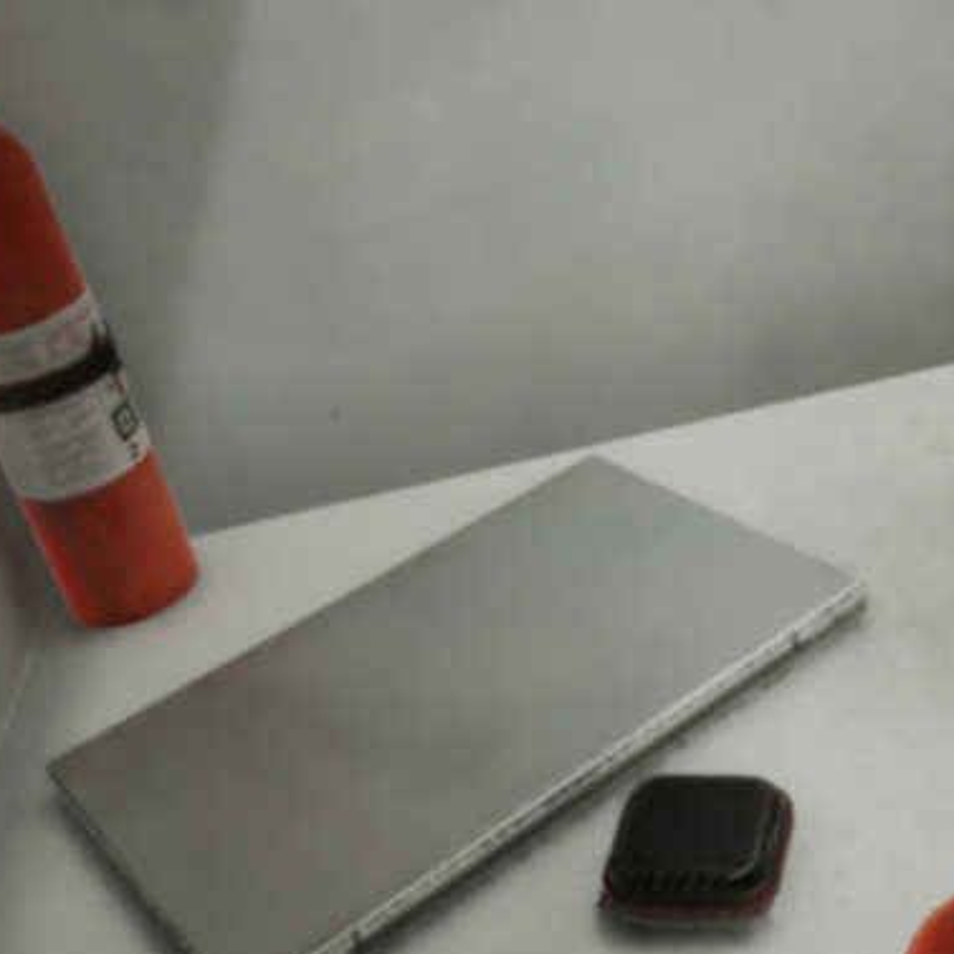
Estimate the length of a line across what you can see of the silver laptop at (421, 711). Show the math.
Actual span ≈ 35.6 cm
Opposite edges: (147, 902), (713, 510)
Span in pixels = √((713 − 147)² + (902 − 510)²) = 688 px
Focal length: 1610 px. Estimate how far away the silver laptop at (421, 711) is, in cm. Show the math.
Depth = focal length × actual span / span in pixels = 1610 × 35.6 / 688 = 83.3 cm
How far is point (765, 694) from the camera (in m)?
0.779
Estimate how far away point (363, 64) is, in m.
0.955
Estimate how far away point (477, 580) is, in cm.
87.8
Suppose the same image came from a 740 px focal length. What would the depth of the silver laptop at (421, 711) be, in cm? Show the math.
Depth = focal length × actual span / span in pixels = 740 × 35.6 / 688 = 38.3 cm
